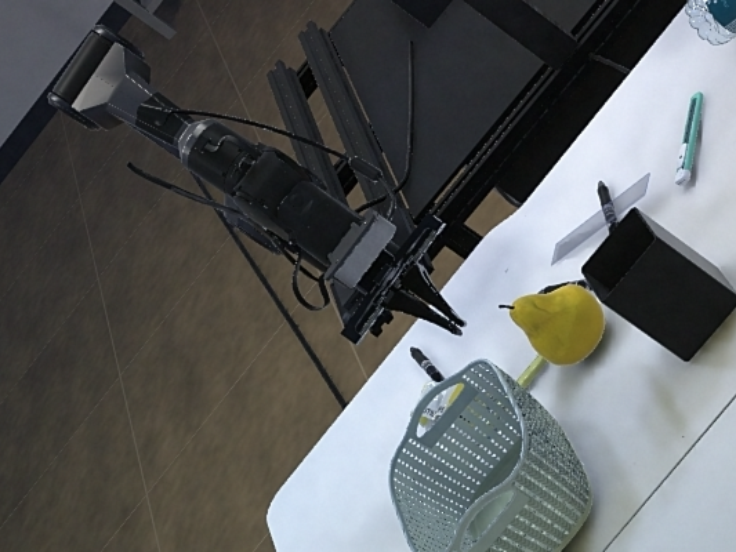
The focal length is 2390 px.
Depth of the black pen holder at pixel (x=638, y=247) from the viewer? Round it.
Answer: 2.1 meters.
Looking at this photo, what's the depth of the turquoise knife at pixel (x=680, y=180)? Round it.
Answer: 2.2 meters.
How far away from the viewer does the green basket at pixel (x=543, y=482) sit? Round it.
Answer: 2.0 meters.
